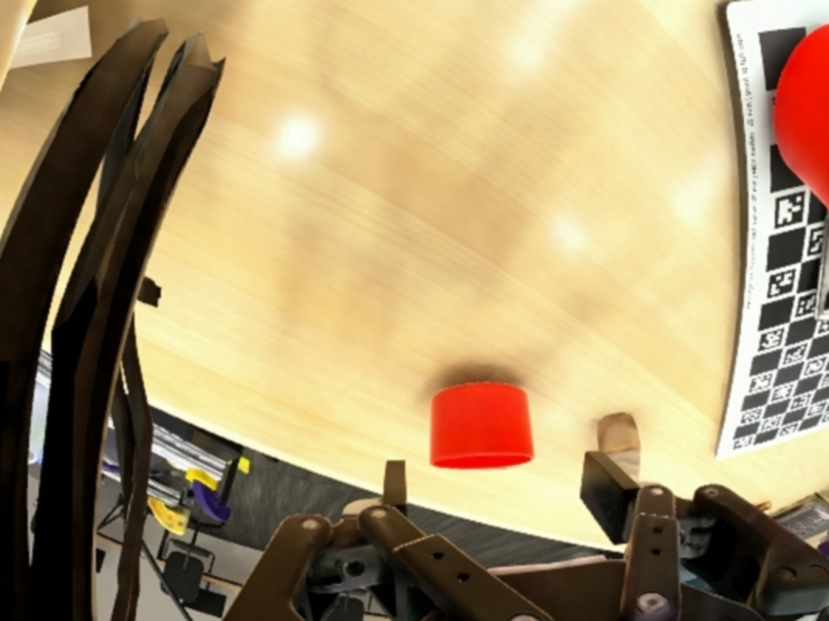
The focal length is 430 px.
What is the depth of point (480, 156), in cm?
12.8
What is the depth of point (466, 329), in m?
0.193
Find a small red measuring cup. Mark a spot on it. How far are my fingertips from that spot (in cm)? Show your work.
Where the fingertips would meet: at (494, 471), depth: about 16.5 cm
Small red measuring cup: at (494, 425), depth: about 18.9 cm
Ahead = object depth - fingertip depth = 18.9 - 16.5 = 2.4 cm
Right of the fingertips: about 0.4 cm
Down from the fingertips: about -1.5 cm
Total distance = sqrt(ahead^2 + right^2 + down^2) = sqrt(2.4^2 + 0.4^2 + (-1.5)^2) = 2.9 cm
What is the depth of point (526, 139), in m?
0.121
